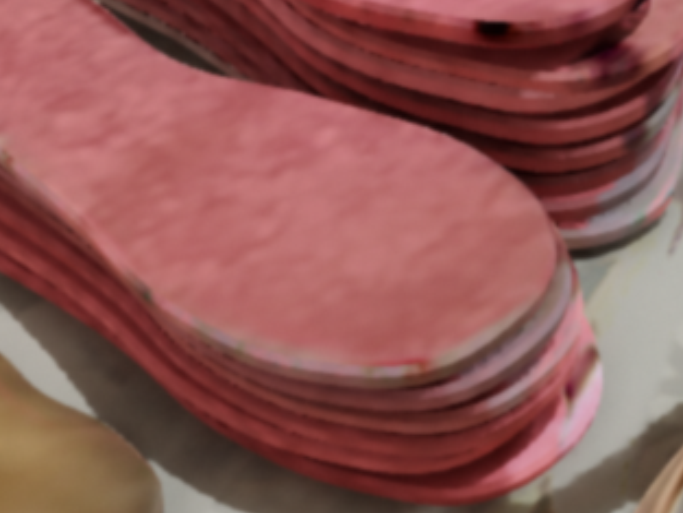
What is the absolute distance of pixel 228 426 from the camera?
286mm

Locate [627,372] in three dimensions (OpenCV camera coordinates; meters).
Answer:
(0.069, 0.028, 0.295)

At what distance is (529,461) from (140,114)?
0.129 metres

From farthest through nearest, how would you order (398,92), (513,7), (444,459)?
(398,92), (513,7), (444,459)

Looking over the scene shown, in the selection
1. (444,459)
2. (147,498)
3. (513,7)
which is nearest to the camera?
(147,498)

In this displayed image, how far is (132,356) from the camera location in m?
0.306

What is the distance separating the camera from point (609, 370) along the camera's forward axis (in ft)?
0.970

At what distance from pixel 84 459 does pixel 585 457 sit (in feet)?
0.371

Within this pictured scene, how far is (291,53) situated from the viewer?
0.345 metres

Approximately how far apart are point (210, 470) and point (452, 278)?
2.94 inches

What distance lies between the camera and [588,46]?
0.980ft

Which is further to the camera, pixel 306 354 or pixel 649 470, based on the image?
pixel 649 470

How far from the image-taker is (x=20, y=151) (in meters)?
0.302

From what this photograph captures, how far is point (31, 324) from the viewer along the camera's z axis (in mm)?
318

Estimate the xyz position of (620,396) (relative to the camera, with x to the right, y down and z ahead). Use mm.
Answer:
(66, 33, 290)

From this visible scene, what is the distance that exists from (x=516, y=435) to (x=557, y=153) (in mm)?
73

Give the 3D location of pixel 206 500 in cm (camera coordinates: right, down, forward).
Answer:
(-3.1, 5.6, 27.7)

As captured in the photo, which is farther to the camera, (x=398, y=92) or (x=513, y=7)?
(x=398, y=92)

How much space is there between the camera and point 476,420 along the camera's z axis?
257 millimetres

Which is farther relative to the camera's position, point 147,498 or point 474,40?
point 474,40

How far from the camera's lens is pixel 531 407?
0.265 meters

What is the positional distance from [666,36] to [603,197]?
0.043 m

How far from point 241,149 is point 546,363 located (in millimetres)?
90
